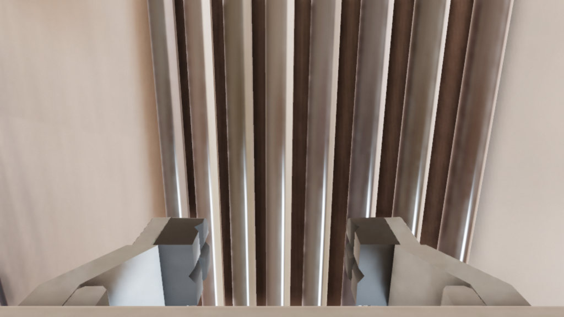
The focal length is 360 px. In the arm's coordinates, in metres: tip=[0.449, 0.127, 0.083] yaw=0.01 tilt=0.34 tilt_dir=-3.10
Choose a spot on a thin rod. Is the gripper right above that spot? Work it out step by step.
Thin rod: at (207, 136)
Where the gripper would land: (305, 197)
Error right in the image: about -0.038 m
Error up in the image: about 0.020 m
Image right, in the arm's axes = (cos(yaw), sin(yaw)) = (cos(0.01), sin(0.01)) = (1.000, 0.010)
Image up, in the arm's axes = (-sin(yaw), cos(yaw)) = (-0.010, 1.000)
Move = error right * image right + error up * image up = -0.038 * (1.000, 0.010) + 0.020 * (-0.010, 1.000) = (-0.038, 0.020) m
Target = tip + move = (0.449, 0.127) + (-0.038, 0.020) = (0.411, 0.147) m
Distance to move = sqrt((-0.038)^2 + 0.020^2) = 0.043 m
Lined up (within 0.02 m)? 0.043 >= 0.02, so no
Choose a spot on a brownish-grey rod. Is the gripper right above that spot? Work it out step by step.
Brownish-grey rod: at (473, 121)
Where the gripper would land: (305, 197)
Error right in the image: about 0.051 m
Error up in the image: about 0.032 m
Image right, in the arm's axes = (cos(yaw), sin(yaw)) = (cos(0.01), sin(0.01)) = (1.000, 0.010)
Image up, in the arm's axes = (-sin(yaw), cos(yaw)) = (-0.010, 1.000)
Move = error right * image right + error up * image up = 0.051 * (1.000, 0.010) + 0.032 * (-0.010, 1.000) = (0.051, 0.033) m
Target = tip + move = (0.449, 0.127) + (0.051, 0.033) = (0.500, 0.160) m
Distance to move = sqrt(0.051^2 + 0.033^2) = 0.061 m
Lined up (within 0.02 m)? 0.061 >= 0.02, so no
